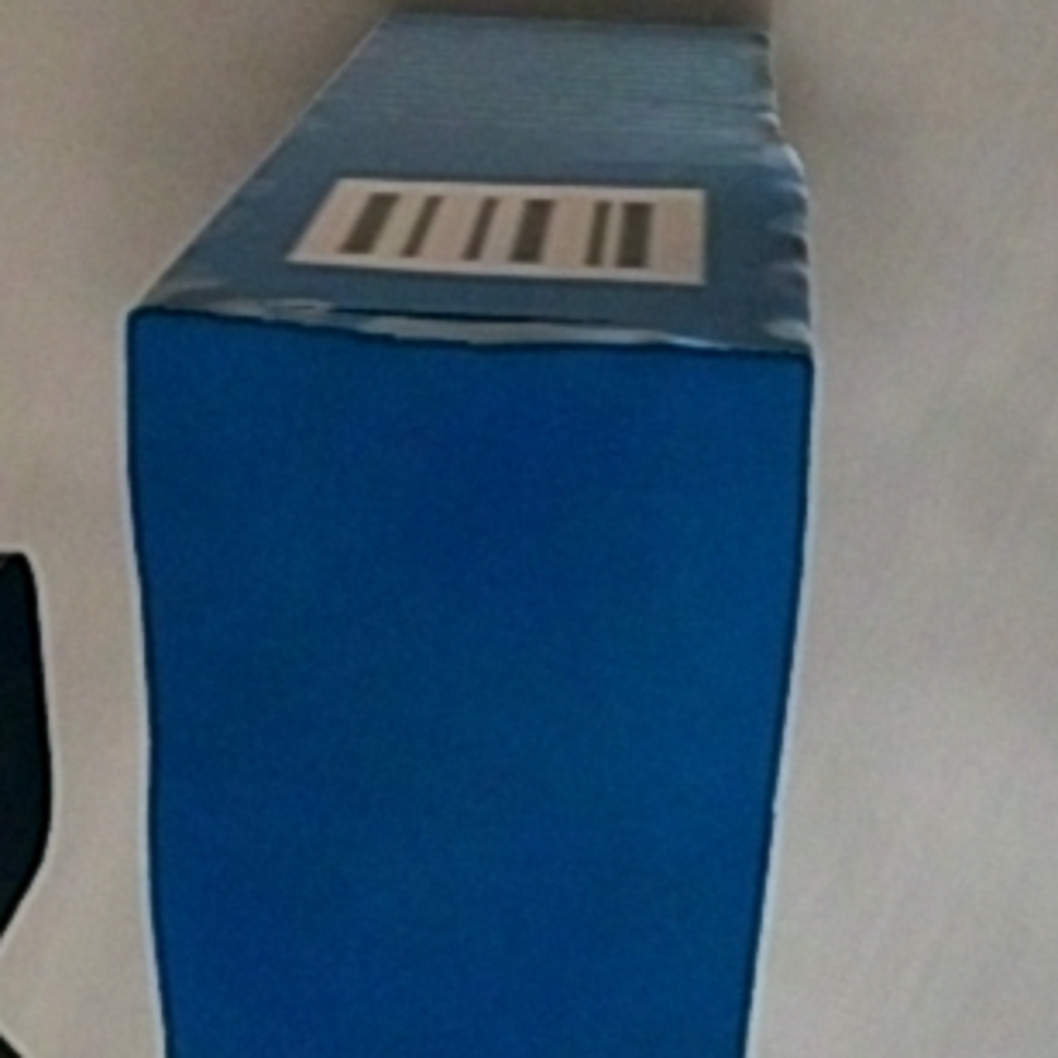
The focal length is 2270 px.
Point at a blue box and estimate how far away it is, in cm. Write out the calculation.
Location: (489, 499)
Opposite edges: (140, 599), (803, 574)
Span in the image = √((803 - 140)² + (599 - 574)²) = 663 px
Physical span ≈ 4.9 cm
Depth = focal length × physical span / span in the image = 2270 × 4.9 / 663 = 16.8 cm
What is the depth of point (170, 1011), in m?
0.17
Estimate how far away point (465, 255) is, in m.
0.18
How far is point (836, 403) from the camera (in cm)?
30.8
